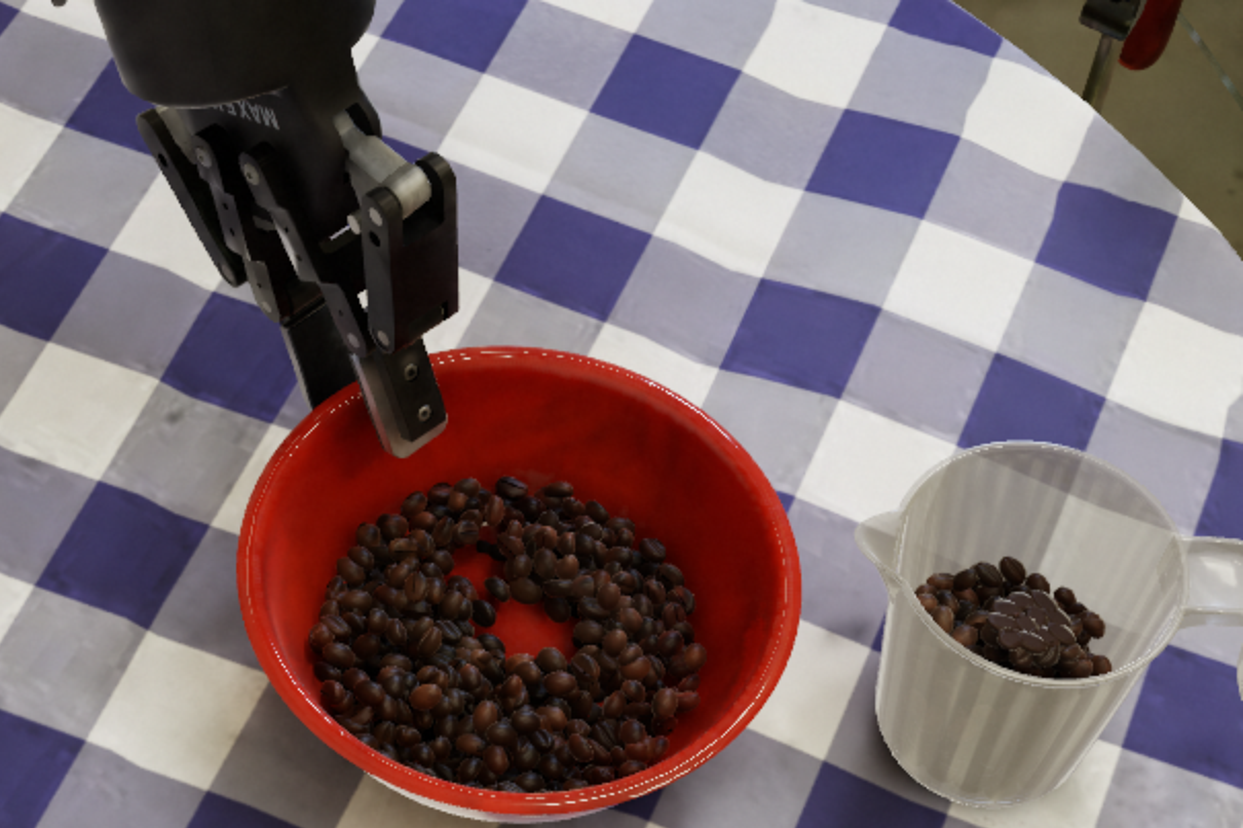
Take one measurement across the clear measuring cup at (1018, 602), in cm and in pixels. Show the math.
Actual size ≈ 10.4 cm
Endpoints: (879, 725), (1148, 489)
Apparent size = √((1148 - 879)² + (725 - 489)²) = 358 px
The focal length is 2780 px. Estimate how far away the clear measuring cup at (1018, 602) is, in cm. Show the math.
Distance = focal length · actual size / apparent size = 2780 · 10.4 / 358 = 80.8 cm
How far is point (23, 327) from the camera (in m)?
0.913
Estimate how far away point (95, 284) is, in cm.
92.5
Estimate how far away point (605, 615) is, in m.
0.840
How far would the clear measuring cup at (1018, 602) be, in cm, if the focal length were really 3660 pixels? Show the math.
Distance = focal length · actual size / apparent size = 3660 · 10.4 / 358 = 106.3 cm
